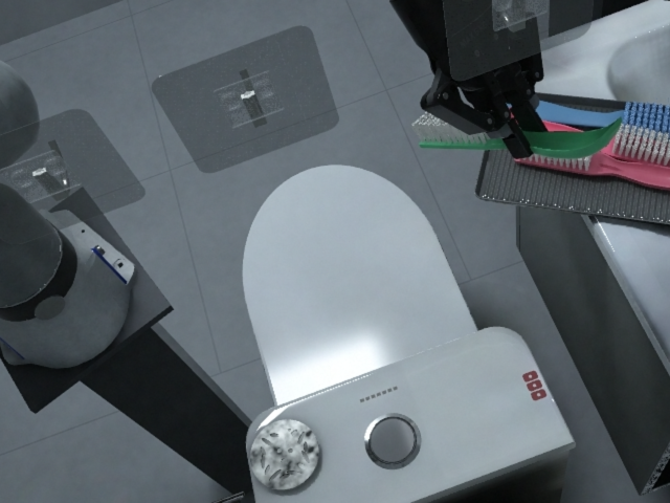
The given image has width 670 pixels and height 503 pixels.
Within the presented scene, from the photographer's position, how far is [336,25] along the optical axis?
232.7 centimetres

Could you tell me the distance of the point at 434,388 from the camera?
3.243ft

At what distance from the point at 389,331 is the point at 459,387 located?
1.352 ft

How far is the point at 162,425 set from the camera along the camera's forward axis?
4.364 ft

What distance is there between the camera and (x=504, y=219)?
1939mm

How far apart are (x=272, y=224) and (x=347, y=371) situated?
323 millimetres

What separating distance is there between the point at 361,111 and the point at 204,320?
67.1cm

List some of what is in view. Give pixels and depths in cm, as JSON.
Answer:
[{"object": "green scrub brush", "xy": [589, 144], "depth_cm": 68.2}, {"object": "round drain cover", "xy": [280, 462], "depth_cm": 97.4}, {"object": "pink scrub brush", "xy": [640, 148], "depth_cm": 97.1}, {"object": "wall hook", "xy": [254, 117], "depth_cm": 32.3}]

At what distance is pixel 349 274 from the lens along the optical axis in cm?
145.7

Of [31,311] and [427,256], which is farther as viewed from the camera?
[427,256]

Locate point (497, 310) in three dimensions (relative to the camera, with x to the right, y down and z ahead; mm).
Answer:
(357, 130, 1835)

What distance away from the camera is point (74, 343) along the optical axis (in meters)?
0.977

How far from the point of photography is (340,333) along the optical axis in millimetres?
1407

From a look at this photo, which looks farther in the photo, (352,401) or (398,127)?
(398,127)

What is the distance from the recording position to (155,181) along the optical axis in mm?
2190

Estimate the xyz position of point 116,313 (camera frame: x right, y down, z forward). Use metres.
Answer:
(-0.259, 0.074, 1.007)

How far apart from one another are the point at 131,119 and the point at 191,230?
420 mm
